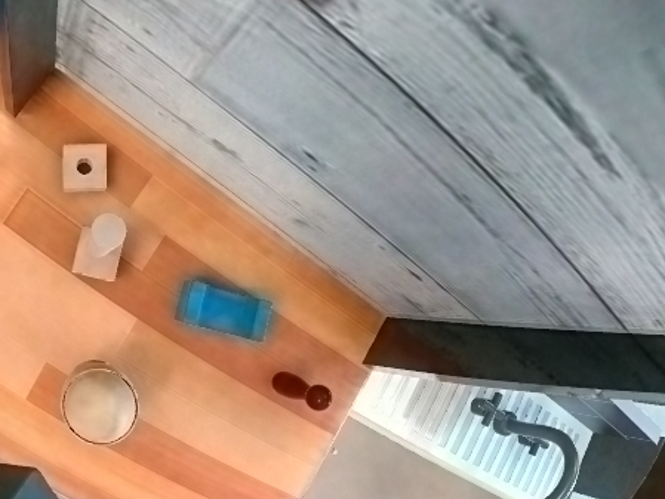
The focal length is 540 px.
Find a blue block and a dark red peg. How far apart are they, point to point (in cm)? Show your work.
Blue block: at (209, 299), depth ~ 35.9 cm
Dark red peg: at (320, 400), depth ~ 33.5 cm
Gap in the image plane ~ 10.0 cm
Depth gap = 35.9 - 33.5 = 2.4 cm
Straight-line distance = sqrt(gap in the image plane**2 + depth gap**2) = sqrt(10.0**2 + 2.4**2) = 10.3 cm
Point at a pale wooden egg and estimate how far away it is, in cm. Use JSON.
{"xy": [86, 403], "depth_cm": 26.1}
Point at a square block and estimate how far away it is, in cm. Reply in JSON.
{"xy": [74, 151], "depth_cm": 31.4}
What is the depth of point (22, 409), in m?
0.30
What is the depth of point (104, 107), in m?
0.34
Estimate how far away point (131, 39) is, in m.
0.24
